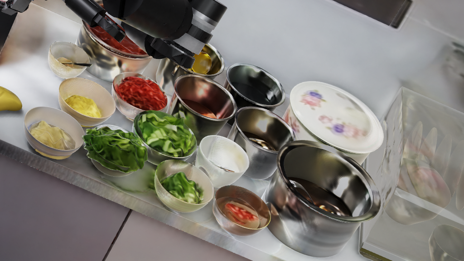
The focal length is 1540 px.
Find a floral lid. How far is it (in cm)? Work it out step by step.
Location: (317, 104)
Edge pixels: (291, 90), (381, 144)
Size in the image = √((381 − 291)² + (144 − 90)²) = 105 px
Physical size ≈ 26.8 cm
Distance from the camera = focal length × physical size / size in the image = 1540 × 26.8 / 105 = 393.1 cm
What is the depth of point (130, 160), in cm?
353.6
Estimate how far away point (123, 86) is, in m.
3.782
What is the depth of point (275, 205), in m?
3.661
